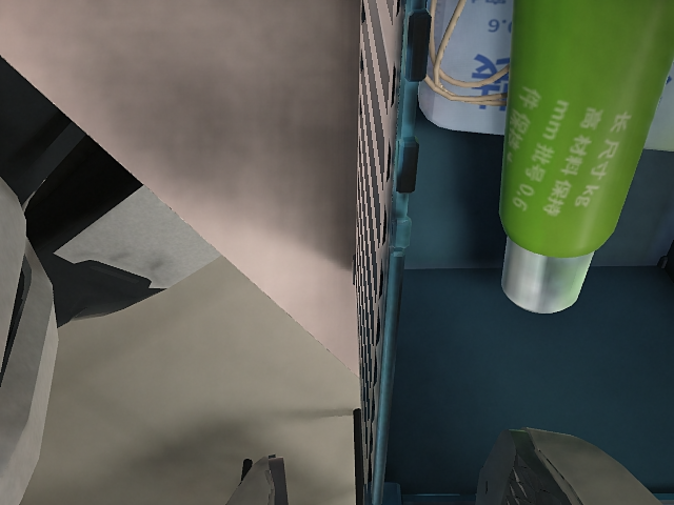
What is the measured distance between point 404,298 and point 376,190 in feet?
0.290

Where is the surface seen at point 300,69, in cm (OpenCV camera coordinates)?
(-1.0, -5.0, 16.4)

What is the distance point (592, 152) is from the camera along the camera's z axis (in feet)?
0.404

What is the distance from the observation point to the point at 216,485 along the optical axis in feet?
5.522

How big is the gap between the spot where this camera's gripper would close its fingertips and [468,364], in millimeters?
71

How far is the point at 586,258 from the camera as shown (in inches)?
5.71

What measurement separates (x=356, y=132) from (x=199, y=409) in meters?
1.402

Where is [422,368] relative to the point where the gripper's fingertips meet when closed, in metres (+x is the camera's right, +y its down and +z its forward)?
(0.016, -0.004, 0.063)

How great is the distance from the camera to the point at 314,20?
156mm

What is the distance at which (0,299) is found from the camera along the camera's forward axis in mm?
194

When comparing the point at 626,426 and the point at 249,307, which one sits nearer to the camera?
the point at 626,426

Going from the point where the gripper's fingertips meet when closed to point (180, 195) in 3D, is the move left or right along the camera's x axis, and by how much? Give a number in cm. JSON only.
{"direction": "left", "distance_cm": 5.7}

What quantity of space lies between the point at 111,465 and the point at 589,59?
1.752m

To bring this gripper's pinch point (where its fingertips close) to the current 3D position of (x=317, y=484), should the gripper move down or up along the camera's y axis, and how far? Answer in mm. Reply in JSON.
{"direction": "down", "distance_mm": 612}

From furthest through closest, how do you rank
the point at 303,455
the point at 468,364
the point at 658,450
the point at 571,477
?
the point at 303,455, the point at 468,364, the point at 658,450, the point at 571,477

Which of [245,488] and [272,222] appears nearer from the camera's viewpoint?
[245,488]

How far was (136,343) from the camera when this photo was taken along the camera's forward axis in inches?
52.02

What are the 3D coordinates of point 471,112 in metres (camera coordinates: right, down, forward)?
(0.031, -0.033, 0.139)

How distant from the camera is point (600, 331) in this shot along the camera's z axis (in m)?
0.181

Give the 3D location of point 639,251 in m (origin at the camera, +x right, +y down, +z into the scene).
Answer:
(0.101, 0.000, 0.200)

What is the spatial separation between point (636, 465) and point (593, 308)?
0.054 meters

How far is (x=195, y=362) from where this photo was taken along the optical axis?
1.361m

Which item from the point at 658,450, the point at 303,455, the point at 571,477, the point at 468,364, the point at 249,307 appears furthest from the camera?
the point at 303,455

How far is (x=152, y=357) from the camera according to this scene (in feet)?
4.427

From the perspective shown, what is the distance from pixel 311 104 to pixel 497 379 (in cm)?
9.3

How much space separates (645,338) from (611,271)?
30 mm
